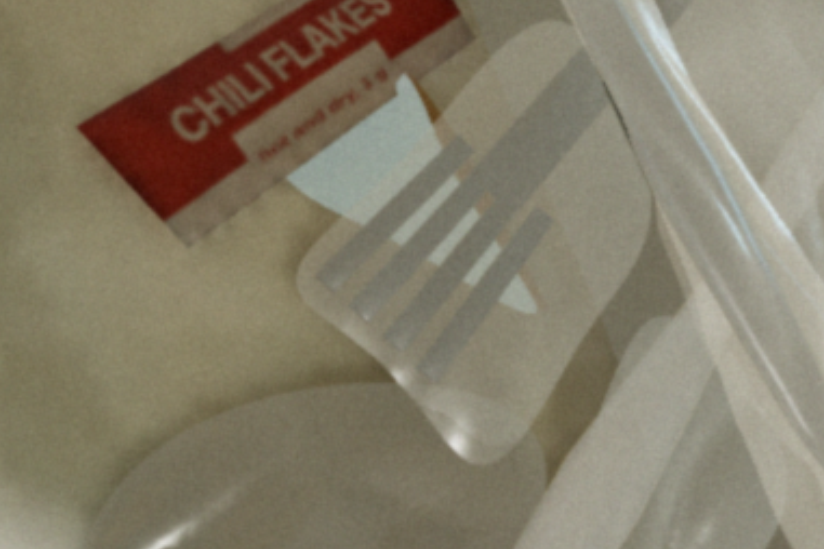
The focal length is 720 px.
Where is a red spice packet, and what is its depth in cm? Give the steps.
Position in the image: (353, 48)
Opposite edges: (241, 26), (319, 150)
Span in the image = √((319 - 241)² + (150 - 26)²) = 146 px
True span ≈ 2.4 cm
Distance from the camera = focal length · true span / span in the image = 720 · 2.4 / 146 = 11.8 cm
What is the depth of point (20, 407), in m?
0.09
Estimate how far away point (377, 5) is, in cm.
12.2
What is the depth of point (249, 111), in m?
0.11
